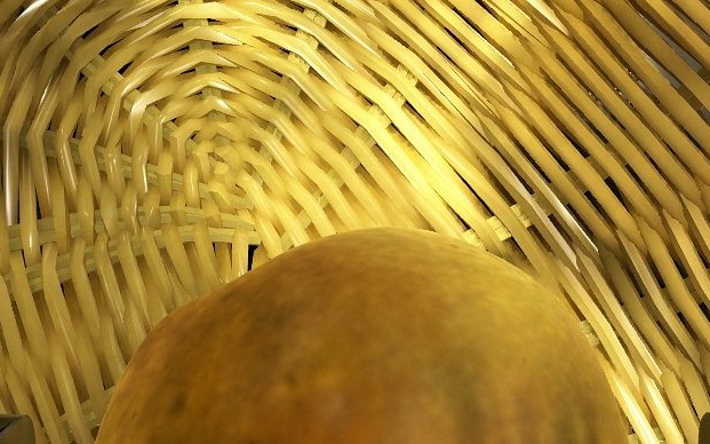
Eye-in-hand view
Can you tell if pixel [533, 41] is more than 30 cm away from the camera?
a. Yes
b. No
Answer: b.
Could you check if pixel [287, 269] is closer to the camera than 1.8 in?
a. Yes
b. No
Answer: b.
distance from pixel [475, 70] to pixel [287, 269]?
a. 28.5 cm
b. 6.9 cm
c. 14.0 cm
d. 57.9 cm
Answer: b.
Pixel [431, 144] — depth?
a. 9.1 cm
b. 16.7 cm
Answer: b.
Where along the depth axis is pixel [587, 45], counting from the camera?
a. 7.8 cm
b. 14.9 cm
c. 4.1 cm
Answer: b.
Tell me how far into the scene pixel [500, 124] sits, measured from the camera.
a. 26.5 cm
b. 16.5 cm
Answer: b.
